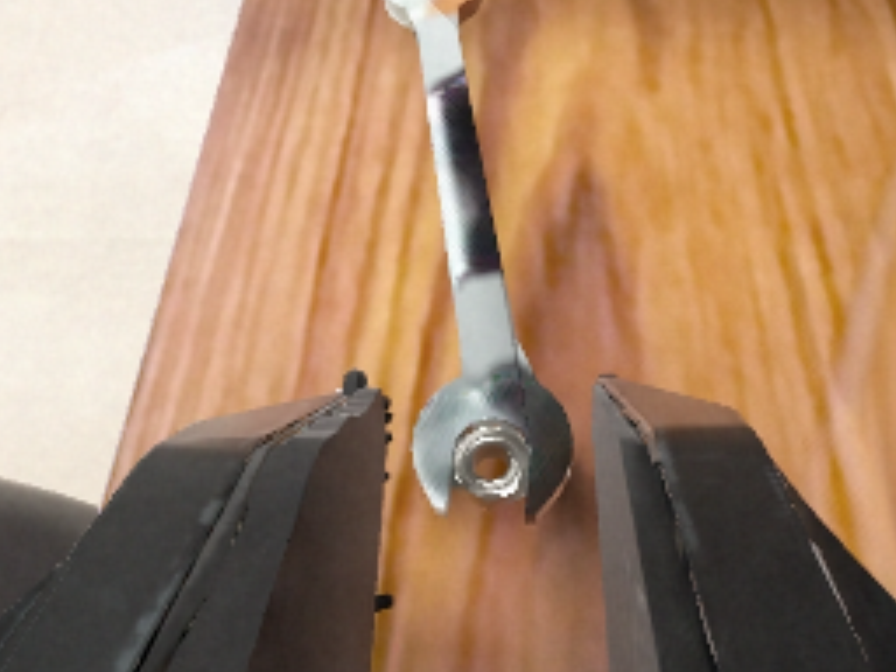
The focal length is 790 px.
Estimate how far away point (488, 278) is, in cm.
10.5
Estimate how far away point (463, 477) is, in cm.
9.1
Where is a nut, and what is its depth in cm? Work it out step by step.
Location: (488, 442)
Edge pixels: (486, 510), (494, 424)
Apparent span = sqrt((494 - 486)^2 + (510 - 424)^2) = 86 px
Real span ≈ 1.0 cm
Depth = focal length * real span / apparent span = 790 * 1.0 / 86 = 9.2 cm
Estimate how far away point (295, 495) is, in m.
0.044
